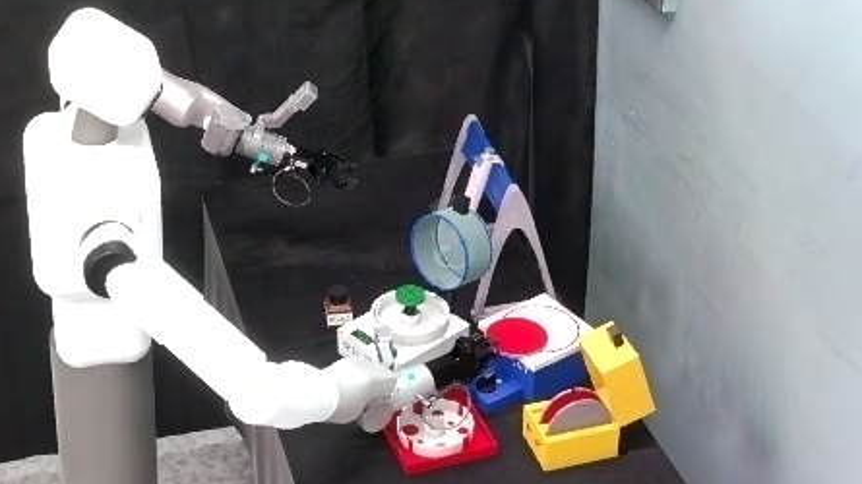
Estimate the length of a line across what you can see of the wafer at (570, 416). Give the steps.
Actual span ≈ 9.7 cm
Endpoints: (550, 421), (607, 409)
Span in pixels = √((607 − 550)² + (421 − 409)²) = 58 px
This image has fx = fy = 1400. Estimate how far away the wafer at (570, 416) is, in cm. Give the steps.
Distance from the camera = focal length × actual span ÷ span in pixels = 1400 × 9.7 ÷ 58 = 234.1 cm
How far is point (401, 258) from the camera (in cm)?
279.2
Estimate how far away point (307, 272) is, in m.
2.760
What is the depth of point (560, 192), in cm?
322.4
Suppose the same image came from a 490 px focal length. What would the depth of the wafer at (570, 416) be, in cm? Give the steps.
Distance from the camera = focal length × actual span ÷ span in pixels = 490 × 9.7 ÷ 58 = 81.9 cm
